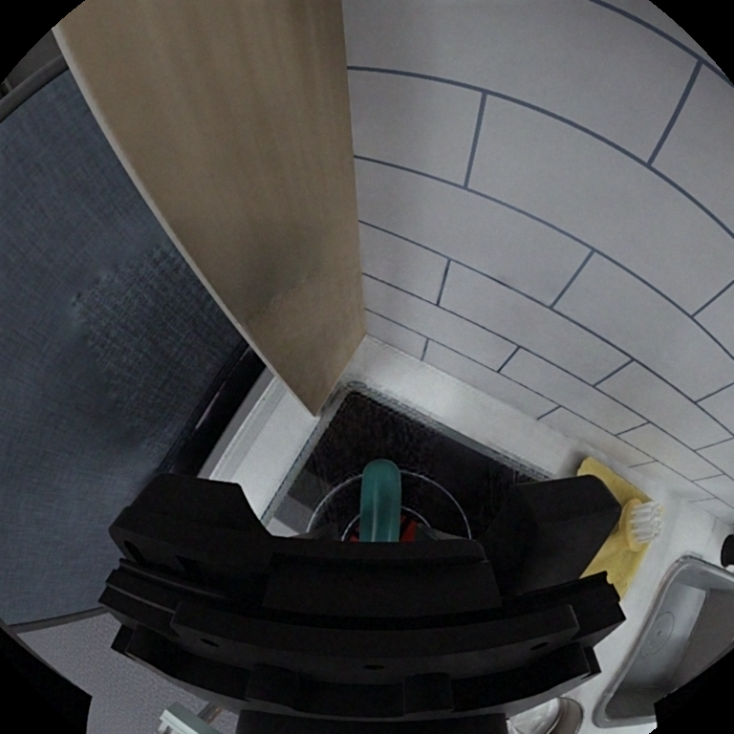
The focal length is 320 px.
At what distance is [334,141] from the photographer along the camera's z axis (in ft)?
0.293

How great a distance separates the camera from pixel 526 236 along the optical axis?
0.098 m

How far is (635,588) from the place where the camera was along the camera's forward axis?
0.148m

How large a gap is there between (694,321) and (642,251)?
0.127ft

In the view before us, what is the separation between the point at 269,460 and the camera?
20.7cm

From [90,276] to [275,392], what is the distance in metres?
0.151

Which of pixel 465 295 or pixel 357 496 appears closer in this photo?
pixel 465 295

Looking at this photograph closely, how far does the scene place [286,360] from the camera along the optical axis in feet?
0.465

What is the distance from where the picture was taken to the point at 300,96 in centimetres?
6.5

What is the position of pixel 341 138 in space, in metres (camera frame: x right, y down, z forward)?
(-0.009, -0.080, 0.091)

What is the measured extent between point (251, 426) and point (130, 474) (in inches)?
5.39

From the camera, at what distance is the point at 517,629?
0.024m

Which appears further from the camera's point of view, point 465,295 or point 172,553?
point 465,295

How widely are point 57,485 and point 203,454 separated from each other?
183 mm

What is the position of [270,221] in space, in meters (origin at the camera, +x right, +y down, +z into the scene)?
(-0.029, -0.044, 0.087)

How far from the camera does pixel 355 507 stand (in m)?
0.190

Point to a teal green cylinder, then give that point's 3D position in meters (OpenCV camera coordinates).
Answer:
(375, 487), at (0.005, 0.069, 0.172)

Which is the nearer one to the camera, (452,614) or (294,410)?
(452,614)
